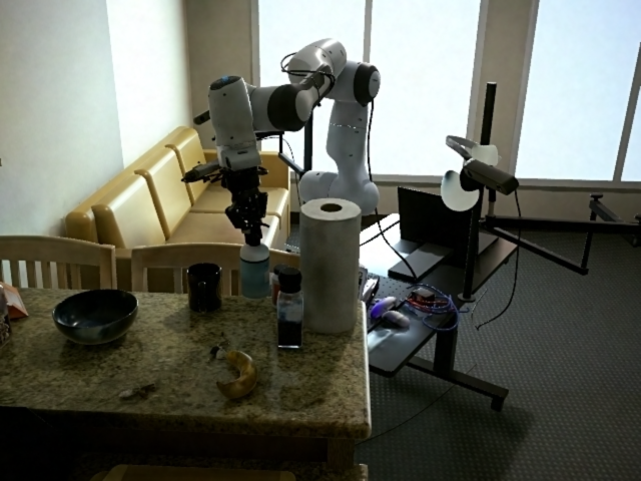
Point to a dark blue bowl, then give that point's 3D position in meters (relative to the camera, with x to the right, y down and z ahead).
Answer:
(73,315), at (-0.572, 0.173, 1.423)

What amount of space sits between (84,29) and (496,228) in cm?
194.6

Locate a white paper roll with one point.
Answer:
[340,289]

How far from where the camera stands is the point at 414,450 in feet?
8.139

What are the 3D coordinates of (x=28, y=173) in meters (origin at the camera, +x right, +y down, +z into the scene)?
(-1.056, -0.241, 2.221)

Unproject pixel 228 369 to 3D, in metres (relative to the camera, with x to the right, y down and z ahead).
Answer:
(-0.191, 0.268, 1.278)

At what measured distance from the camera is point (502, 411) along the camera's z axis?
2.723 metres

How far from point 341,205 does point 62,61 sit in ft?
5.414

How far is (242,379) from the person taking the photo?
1187mm

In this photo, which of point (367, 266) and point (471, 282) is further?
point (367, 266)

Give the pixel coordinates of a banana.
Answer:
(233,387)

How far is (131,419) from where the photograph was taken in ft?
3.721

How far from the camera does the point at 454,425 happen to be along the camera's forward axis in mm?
2629

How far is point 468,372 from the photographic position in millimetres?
2992

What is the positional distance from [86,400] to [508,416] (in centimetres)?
203.3

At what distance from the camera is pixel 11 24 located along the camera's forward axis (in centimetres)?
207.7

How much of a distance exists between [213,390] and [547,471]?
5.617 feet

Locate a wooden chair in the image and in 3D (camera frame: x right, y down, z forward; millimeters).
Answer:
(34, 244), at (-806, 10, 1730)

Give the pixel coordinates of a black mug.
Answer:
(197, 284)

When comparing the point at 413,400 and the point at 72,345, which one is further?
the point at 413,400

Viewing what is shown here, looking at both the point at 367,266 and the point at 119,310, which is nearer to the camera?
the point at 119,310

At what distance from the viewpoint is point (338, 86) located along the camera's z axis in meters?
1.623
